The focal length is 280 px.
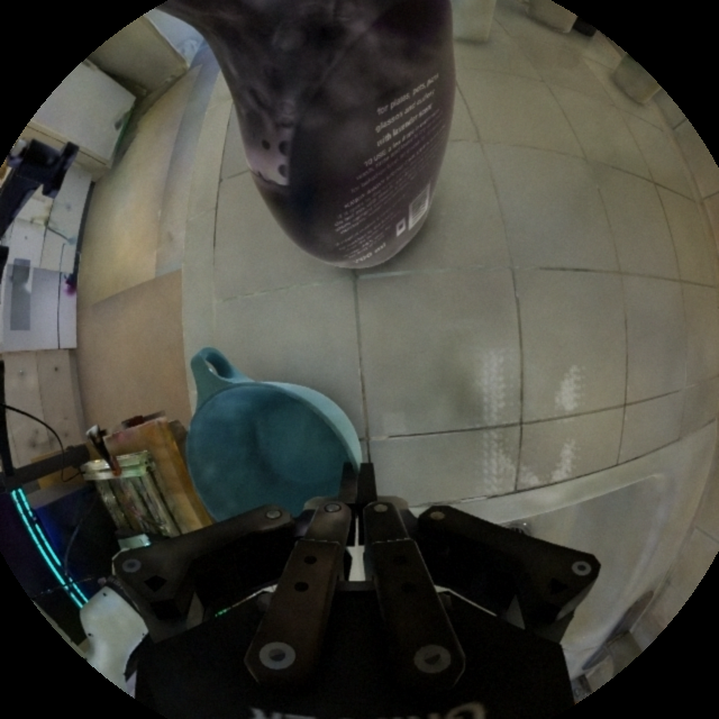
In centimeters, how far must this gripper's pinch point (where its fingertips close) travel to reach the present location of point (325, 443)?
5.4

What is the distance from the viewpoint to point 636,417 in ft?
0.527

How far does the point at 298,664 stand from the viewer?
0.025 m

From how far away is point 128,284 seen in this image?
49.47 inches

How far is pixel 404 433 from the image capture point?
18.8 centimetres

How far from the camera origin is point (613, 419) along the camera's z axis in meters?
0.165

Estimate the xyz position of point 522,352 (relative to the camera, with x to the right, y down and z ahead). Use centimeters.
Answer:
(11.5, -0.5, 17.4)

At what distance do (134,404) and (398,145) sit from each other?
6.138ft

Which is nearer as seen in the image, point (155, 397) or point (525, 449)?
point (525, 449)

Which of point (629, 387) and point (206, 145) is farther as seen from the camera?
point (206, 145)

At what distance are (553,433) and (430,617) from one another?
193 mm

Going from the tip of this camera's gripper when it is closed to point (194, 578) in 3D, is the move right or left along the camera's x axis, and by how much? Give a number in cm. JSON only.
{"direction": "left", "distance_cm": 4.1}

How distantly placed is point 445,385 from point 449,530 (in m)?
0.122

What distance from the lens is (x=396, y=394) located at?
0.612 feet

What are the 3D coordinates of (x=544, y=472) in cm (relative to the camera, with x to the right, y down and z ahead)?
(14.6, 8.9, 17.6)

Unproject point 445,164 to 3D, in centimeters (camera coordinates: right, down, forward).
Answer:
(6.5, -14.8, 17.1)

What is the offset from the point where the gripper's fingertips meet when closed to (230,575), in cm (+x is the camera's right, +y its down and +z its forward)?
(-3.6, 0.4, -6.9)

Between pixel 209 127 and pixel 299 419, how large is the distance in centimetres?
30.8

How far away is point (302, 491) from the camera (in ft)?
0.586

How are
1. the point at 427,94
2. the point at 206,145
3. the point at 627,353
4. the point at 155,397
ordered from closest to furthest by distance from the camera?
the point at 427,94, the point at 627,353, the point at 206,145, the point at 155,397

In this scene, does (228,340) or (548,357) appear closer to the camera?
(548,357)

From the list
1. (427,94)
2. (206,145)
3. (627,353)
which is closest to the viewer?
(427,94)

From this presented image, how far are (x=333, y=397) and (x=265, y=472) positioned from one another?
0.241 feet

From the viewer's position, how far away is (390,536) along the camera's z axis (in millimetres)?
67

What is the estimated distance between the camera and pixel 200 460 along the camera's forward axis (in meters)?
0.138

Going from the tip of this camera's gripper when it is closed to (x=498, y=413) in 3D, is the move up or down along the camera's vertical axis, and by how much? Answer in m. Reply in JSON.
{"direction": "up", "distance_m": 0.021}

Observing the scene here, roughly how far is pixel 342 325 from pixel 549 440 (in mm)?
180
